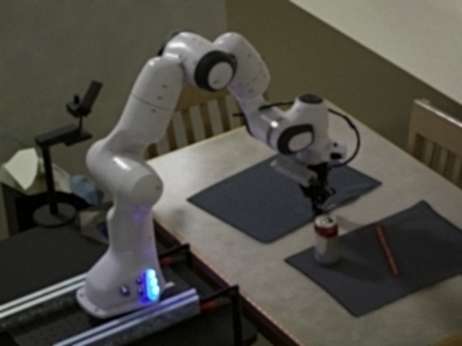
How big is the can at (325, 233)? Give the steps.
Real size ≈ 12.7 cm
Endpoints: (325, 215), (327, 265)
Size in the image = √((327 - 325)² + (265 - 215)²) = 50 px
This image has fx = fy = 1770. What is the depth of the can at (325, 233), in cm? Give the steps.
Depth = focal length · real size / size in the image = 1770 · 12.7 / 50 = 449.6 cm
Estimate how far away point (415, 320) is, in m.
4.30
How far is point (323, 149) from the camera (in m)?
4.58
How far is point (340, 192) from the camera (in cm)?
482.6
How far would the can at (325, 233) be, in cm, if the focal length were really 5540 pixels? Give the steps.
Depth = focal length · real size / size in the image = 5540 · 12.7 / 50 = 1407.2 cm
